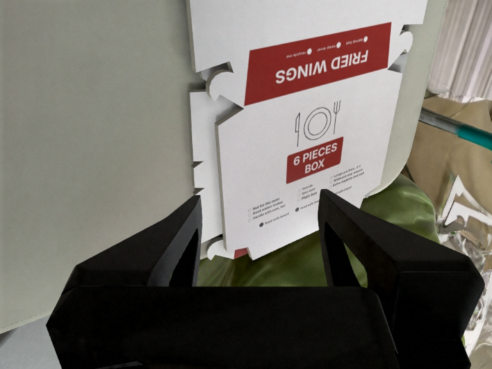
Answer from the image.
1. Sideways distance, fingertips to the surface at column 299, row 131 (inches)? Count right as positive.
1.6
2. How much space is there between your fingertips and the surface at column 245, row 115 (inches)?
6.4
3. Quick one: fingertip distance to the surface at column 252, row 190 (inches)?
7.7
